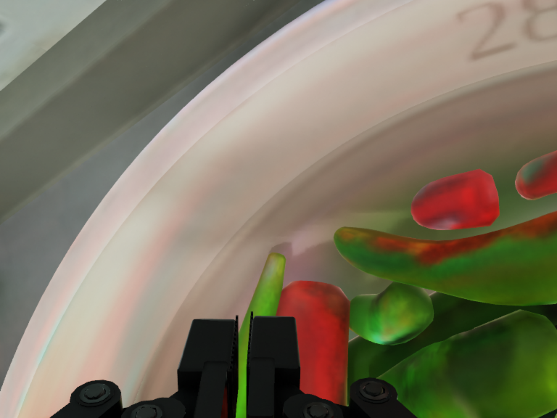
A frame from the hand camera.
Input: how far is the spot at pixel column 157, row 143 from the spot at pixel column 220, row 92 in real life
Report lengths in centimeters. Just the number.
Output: 1.8
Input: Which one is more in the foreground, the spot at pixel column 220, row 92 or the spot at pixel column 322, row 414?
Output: spot at pixel column 322, row 414
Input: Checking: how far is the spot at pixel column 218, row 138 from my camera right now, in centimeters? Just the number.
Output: 12.5
